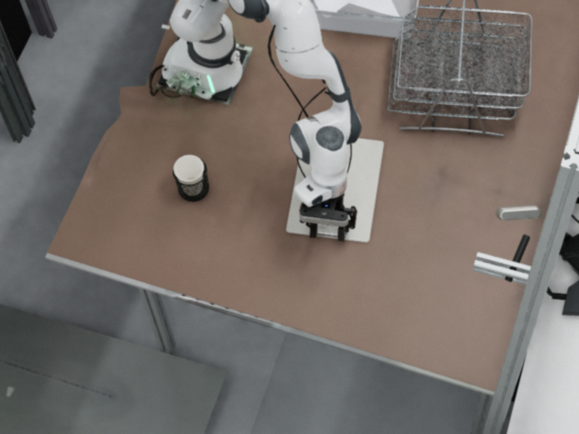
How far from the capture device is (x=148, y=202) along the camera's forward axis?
3437 mm

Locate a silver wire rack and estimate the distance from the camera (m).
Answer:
[457,34], 3.525 m

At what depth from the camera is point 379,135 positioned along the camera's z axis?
3.504 metres

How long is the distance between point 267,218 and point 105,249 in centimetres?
43.0

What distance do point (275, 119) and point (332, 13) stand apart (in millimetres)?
339

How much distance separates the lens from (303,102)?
3563 mm

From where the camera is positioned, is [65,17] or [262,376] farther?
[65,17]

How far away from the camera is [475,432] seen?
3756mm

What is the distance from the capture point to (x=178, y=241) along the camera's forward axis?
3379 mm

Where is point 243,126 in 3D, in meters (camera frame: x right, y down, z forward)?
(-0.127, -0.247, 3.535)

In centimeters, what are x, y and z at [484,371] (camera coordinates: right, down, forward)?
(48.0, 38.0, 317.8)

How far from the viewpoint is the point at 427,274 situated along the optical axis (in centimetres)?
330.5

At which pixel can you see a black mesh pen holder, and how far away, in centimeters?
[194,199], 343.3 centimeters

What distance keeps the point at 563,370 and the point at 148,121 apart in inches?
51.04

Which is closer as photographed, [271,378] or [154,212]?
[154,212]

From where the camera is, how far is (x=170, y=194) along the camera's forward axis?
11.303ft

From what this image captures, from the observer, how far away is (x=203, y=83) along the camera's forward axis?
3551mm

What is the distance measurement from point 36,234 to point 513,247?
1.685 m
